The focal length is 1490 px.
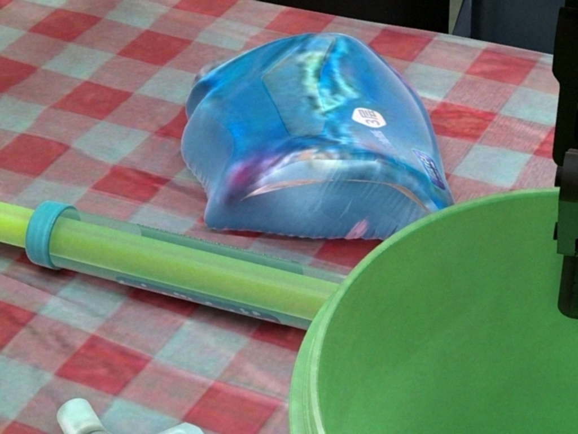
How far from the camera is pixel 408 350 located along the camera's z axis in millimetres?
441

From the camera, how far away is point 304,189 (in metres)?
0.658

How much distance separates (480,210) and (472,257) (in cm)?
1.7

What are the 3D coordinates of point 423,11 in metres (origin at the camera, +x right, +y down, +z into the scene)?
(0.100, -0.153, 1.107)

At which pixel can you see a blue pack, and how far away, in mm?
[248,137], 687 mm

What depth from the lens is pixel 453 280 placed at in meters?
0.434

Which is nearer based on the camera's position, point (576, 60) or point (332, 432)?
point (576, 60)

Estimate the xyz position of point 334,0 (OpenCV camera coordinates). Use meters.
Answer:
(0.031, -0.149, 1.024)

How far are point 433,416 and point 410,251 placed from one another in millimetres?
76

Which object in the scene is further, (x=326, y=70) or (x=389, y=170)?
(x=326, y=70)

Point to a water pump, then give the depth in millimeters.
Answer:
(270,282), 619 millimeters

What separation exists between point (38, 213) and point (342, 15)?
421mm

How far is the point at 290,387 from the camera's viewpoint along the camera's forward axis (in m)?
0.387

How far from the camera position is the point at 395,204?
666mm

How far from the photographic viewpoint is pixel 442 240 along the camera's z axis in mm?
422

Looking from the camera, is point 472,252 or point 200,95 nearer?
point 472,252

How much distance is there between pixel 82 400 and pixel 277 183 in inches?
5.66

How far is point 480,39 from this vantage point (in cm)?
102.1

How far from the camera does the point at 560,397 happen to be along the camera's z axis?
18.75 inches
